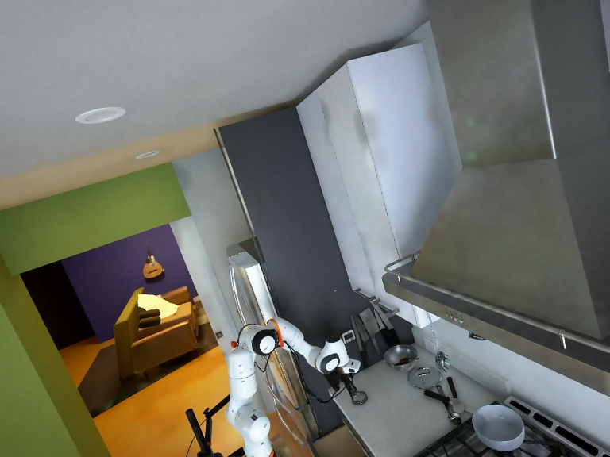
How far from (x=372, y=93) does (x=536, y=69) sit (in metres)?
0.575

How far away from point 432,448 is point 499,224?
3.429ft

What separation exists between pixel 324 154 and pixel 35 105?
3.669 feet

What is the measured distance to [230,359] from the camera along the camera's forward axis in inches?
54.26

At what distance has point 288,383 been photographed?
191.6cm

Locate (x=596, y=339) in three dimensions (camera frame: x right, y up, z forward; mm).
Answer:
(542, -207, 628)

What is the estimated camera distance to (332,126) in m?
1.475

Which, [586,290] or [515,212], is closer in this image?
[586,290]

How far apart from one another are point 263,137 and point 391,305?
1044 mm

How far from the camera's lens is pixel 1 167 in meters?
1.332

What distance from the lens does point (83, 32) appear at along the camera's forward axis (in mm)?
611

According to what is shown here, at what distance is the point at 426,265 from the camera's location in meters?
1.100

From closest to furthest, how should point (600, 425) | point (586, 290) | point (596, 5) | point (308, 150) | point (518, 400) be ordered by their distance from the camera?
point (586, 290) → point (596, 5) → point (600, 425) → point (518, 400) → point (308, 150)

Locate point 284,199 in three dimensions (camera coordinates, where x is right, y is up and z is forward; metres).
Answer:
(-0.108, 0.154, 1.798)

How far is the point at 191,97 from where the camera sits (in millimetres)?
1220

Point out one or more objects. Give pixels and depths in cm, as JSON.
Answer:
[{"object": "refrigerator door", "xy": [252, 290], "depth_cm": 181.5}, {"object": "cabinet door", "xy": [377, 257], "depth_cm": 152.2}]

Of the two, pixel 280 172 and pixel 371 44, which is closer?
pixel 371 44

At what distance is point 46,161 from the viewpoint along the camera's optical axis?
146.0 cm
